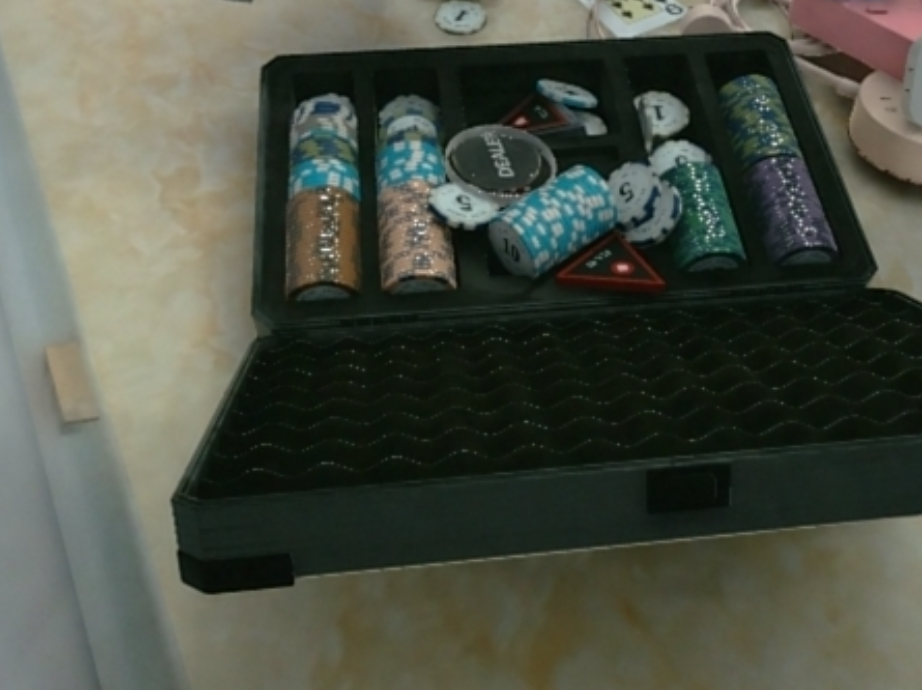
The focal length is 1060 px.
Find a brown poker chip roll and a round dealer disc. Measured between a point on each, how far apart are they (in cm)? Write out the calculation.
Brown poker chip roll: pixel (324, 253), depth ≈ 54.8 cm
Round dealer disc: pixel (525, 168), depth ≈ 59.8 cm
Offset across the image ≈ 11.5 cm
Depth offset = 59.8 - 54.8 = 5.0 cm
Total distance = √(offset across the image² + depth offset²) = √(11.5² + 5.0²) = 12.5 cm
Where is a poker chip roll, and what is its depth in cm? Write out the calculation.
Location: (767, 133)
Opposite edges: (729, 133), (787, 113)
Size in pixels = √((787 - 729)² + (133 - 113)²) = 61 px
Physical size ≈ 3.7 cm
Distance from the camera = focal length · physical size / size in pixels = 1060 · 3.7 / 61 = 64.3 cm
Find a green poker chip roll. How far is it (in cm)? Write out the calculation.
Location: (709, 245)
Opposite edges: (675, 224), (730, 210)
Size in pixels = √((730 - 675)² + (224 - 210)²) = 57 px
Physical size ≈ 3.2 cm
Distance from the camera = focal length · physical size / size in pixels = 1060 · 3.2 / 57 = 59.5 cm
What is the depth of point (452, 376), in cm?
46.2
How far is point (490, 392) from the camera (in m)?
0.445
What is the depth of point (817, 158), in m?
0.624
